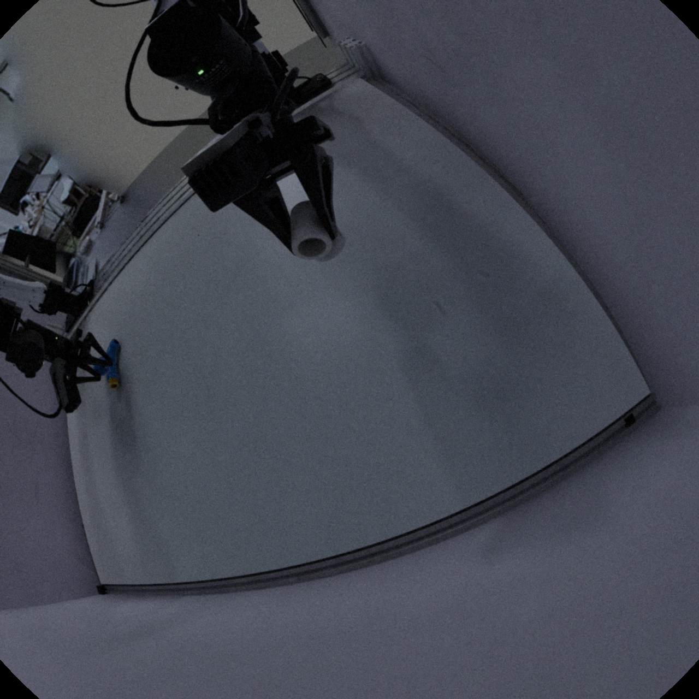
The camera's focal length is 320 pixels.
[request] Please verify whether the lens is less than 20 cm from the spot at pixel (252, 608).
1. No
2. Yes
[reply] 1. No
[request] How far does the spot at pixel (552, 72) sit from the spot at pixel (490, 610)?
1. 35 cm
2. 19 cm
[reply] 1. 35 cm
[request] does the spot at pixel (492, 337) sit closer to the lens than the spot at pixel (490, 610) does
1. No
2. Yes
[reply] 1. No
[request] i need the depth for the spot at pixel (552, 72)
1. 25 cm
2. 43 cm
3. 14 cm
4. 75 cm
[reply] 3. 14 cm
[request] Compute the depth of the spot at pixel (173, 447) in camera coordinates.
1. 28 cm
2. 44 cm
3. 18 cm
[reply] 2. 44 cm
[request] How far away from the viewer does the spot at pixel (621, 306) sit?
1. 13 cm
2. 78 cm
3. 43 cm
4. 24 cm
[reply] 4. 24 cm
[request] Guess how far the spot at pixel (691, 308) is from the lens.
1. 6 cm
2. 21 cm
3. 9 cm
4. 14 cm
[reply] 4. 14 cm
